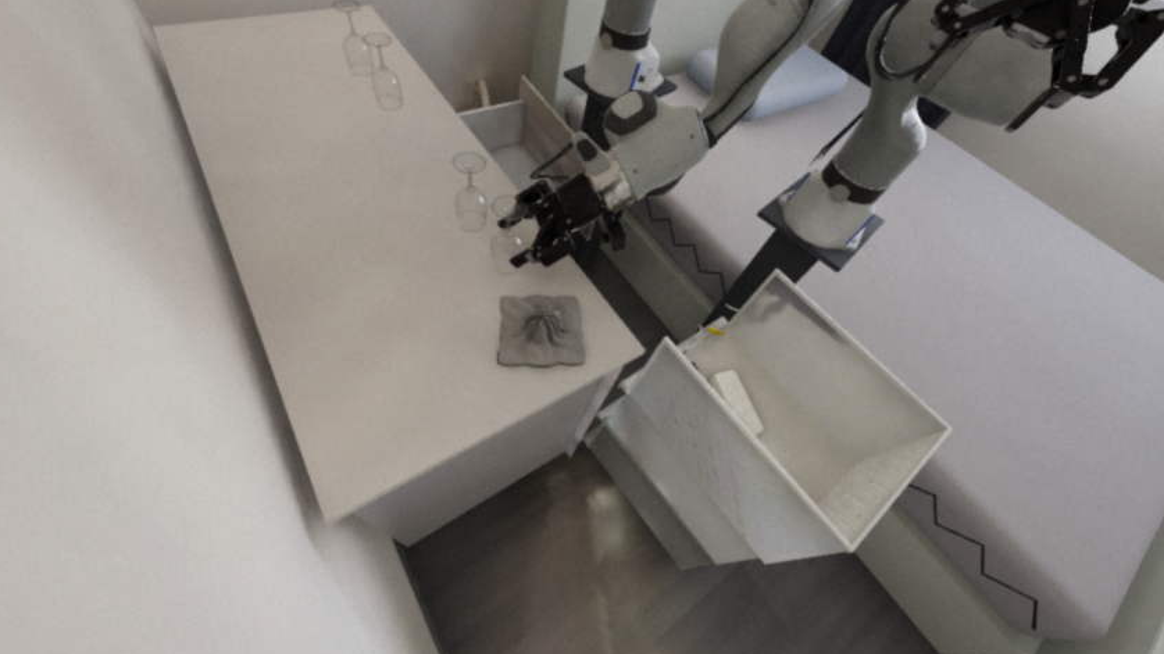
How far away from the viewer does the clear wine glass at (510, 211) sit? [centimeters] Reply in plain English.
It's about 65.0 cm away.
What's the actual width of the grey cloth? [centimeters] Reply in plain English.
Maybe 13.1 cm.
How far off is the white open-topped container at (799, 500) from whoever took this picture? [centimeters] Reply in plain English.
Somewhere near 64.1 cm.
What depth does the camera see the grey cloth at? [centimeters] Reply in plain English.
Approximately 64.8 cm.
